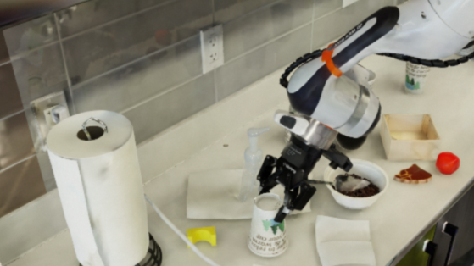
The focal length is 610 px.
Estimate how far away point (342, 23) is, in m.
1.92
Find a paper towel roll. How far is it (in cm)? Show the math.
Position in the image: (103, 174)
Edges: (62, 203), (142, 182)
Size in the image = √((142 - 62)² + (203 - 182)²) = 83 px
Actual size ≈ 14.7 cm
Depth = focal length · actual size / size in the image = 610 · 14.7 / 83 = 108.0 cm
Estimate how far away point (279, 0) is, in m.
1.62
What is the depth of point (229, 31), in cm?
151.9
